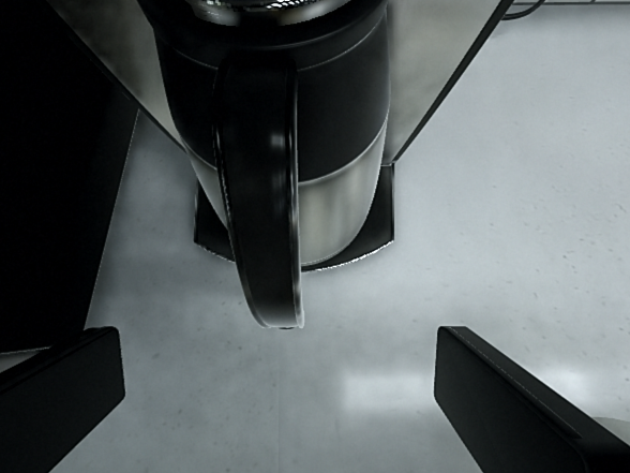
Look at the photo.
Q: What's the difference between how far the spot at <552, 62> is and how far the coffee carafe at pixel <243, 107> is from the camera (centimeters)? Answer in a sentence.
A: The depth gap between the coffee carafe at pixel <243, 107> and the farther spot at <552, 62> is 27.8 centimeters.
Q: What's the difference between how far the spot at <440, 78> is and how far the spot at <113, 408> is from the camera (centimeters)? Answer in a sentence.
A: The depth gap between the spot at <113, 408> and the farther spot at <440, 78> is 10.1 centimeters.
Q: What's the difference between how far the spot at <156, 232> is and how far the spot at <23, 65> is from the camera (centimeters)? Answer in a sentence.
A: The depth gap between the spot at <23, 65> and the farther spot at <156, 232> is 9.9 centimeters.
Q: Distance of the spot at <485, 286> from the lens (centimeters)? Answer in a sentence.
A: The camera is separated from the spot at <485, 286> by 25.3 centimeters.
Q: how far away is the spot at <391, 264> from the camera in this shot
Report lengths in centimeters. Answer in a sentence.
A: In camera coordinates, the spot at <391, 264> has a depth of 26.0 centimeters.
